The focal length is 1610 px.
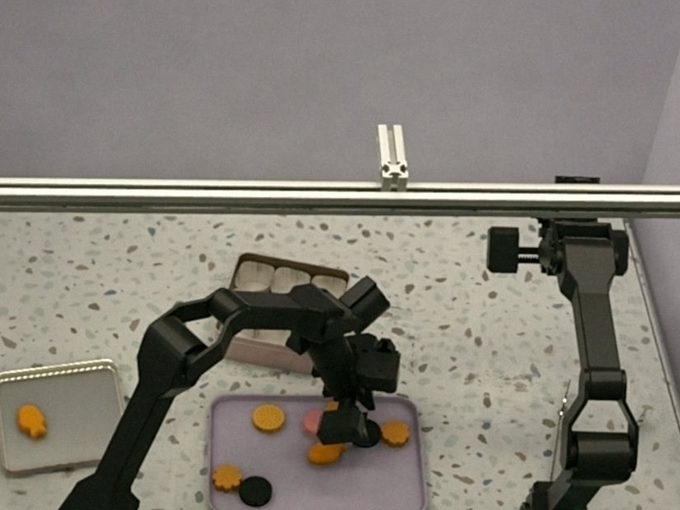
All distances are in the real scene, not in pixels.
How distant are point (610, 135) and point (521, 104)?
0.549 ft

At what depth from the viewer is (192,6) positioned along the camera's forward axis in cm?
239.9

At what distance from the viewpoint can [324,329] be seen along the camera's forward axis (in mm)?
2105

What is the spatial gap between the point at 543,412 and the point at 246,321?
59.6cm

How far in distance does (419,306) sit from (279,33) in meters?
0.476

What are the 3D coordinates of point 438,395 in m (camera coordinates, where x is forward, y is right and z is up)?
(2.387, 0.146, -0.209)

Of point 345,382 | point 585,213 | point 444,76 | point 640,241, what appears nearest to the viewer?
point 585,213

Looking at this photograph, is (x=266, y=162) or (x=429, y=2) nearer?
(x=429, y=2)

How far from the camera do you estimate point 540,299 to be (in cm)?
254.4

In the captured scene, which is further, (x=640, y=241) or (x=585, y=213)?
(x=640, y=241)

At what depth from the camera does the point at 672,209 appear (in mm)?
1292

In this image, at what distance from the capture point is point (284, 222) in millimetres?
2626

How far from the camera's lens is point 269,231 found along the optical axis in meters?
2.610

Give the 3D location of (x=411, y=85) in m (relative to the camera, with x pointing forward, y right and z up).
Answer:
(2.527, 0.113, 0.266)

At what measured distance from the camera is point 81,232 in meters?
2.577

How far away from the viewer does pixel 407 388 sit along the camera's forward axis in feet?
7.848

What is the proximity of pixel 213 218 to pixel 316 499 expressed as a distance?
0.586 meters
